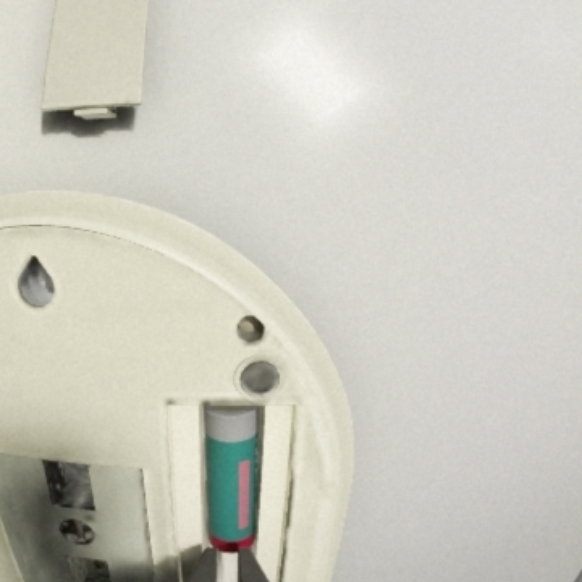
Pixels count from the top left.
The depth of the green battery at (225, 440) is 10 cm.
The distance between the camera and the surface at (23, 341) comes out to 8 cm.
Looking through the camera, the surface at (506, 240) is about 14 cm away.
In camera coordinates, the surface at (550, 181) has a depth of 14 cm.
Of the surface at (359, 354) and the surface at (199, 31), the one with the larger depth is the surface at (359, 354).
Looking through the camera, the surface at (230, 238) is about 12 cm away.
From the viewpoint of this photo, the surface at (317, 307) is 13 cm away.
